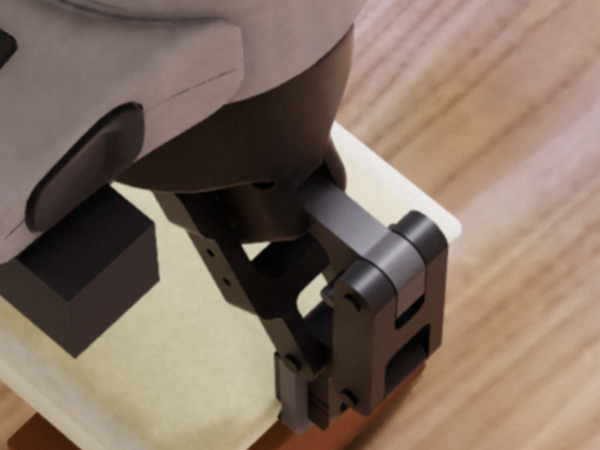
(1) How far from the surface at (407, 103) is the surface at (378, 16)? Reply in plain English.
Solution: They're about 2.9 cm apart.
(2) Find the distance between the surface at (378, 16) and the camera. Reply in plain English.
Solution: Its depth is about 116.6 cm.
(3) What's the distance to the surface at (165, 287) from the camera position? Reply in plain English.
Solution: Estimated at 102.9 cm.
(4) Of the surface at (221, 20) and the surface at (407, 103), which is a longer way from the camera? Reply in plain English.
Solution: It would be the surface at (407, 103).
